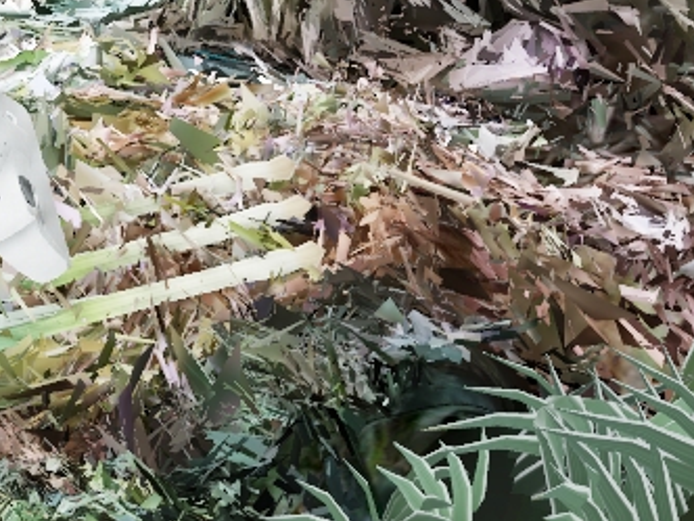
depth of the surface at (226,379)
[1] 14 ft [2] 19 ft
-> [1] 14 ft
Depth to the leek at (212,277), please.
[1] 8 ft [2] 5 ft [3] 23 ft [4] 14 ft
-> [4] 14 ft
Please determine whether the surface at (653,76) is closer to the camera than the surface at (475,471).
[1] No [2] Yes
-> [1] No
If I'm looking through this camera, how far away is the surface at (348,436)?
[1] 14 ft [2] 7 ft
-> [1] 14 ft
